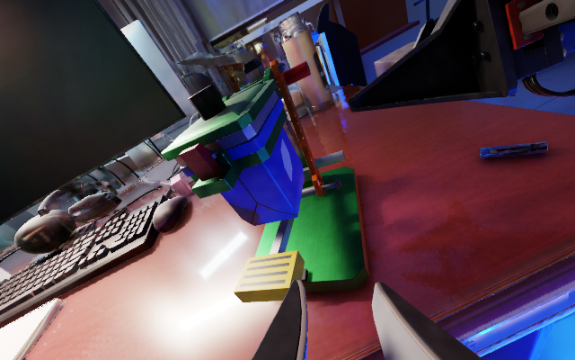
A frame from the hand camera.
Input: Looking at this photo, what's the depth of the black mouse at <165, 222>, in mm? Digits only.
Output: 383
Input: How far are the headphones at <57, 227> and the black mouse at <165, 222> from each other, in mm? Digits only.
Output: 312
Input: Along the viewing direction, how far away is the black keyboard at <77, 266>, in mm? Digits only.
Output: 394
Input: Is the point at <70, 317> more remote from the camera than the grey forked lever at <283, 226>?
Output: Yes.
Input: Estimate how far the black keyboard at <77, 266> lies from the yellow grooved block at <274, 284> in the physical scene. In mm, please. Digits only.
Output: 475
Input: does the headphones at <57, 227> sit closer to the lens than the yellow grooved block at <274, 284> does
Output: No.
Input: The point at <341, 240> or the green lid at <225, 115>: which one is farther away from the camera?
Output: point at <341, 240>
